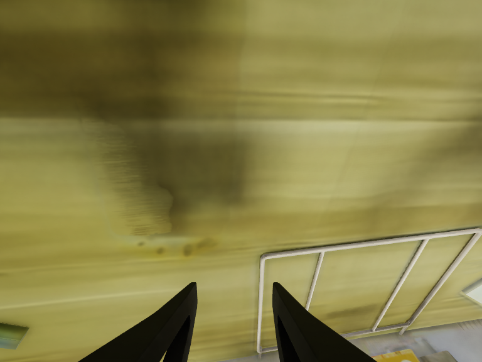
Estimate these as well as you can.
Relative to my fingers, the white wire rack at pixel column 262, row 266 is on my right.
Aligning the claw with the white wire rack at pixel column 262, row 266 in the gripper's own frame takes 0.02 metres to the right and 0.05 metres down.
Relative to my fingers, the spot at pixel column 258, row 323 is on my right.
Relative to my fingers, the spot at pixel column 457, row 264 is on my right.
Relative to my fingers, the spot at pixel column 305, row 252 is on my right.
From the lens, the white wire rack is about 0.20 metres away.
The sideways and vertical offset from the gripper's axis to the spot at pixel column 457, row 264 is 0.27 metres to the right and 0.07 metres down.
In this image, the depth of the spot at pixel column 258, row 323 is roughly 0.25 metres.
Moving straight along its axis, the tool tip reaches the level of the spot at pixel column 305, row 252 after 0.09 metres.
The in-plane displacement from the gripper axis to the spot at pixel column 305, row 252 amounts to 0.07 metres to the right and 0.03 metres down.
